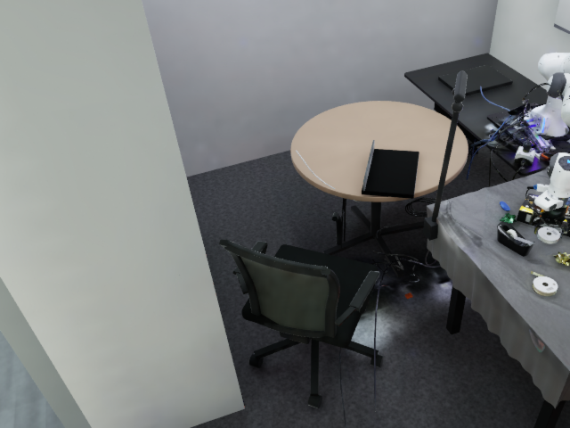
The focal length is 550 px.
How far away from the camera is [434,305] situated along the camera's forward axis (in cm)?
292.1

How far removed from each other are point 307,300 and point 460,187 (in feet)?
6.208

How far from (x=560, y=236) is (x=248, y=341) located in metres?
1.554

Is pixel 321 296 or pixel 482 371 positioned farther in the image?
pixel 482 371

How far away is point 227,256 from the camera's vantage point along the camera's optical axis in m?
3.354

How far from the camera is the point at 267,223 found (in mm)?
3557

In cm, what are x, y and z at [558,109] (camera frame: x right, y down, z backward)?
(128.0, -48.9, -257.4)

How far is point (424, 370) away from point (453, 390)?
0.528 ft

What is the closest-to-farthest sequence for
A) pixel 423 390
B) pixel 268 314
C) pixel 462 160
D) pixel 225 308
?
pixel 268 314 → pixel 423 390 → pixel 462 160 → pixel 225 308

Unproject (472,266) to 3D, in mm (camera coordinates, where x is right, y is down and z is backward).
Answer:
(742, 206, -2179)

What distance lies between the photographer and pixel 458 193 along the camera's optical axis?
3611mm

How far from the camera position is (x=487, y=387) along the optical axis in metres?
2.528

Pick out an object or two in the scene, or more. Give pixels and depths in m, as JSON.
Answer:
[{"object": "laptop", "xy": [390, 170], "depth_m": 2.657}, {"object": "computer", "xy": [481, 78], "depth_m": 3.243}, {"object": "chair", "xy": [311, 293], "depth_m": 2.148}, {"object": "white ribbon spool", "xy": [550, 235], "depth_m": 2.198}, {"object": "black tape dispenser", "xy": [524, 248], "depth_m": 2.122}, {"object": "stop button", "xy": [526, 157], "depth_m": 2.567}]

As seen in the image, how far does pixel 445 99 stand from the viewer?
3134 millimetres

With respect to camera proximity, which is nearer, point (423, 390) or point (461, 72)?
point (461, 72)

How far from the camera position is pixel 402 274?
307.8 centimetres

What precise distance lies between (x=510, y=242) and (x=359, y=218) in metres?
1.370

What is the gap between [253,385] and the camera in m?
2.646
